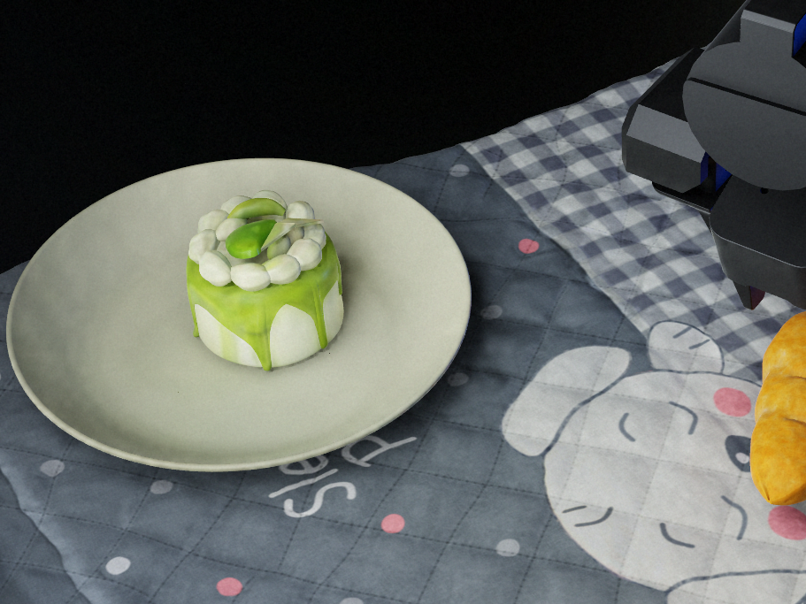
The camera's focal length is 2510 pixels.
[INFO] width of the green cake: 65 mm.
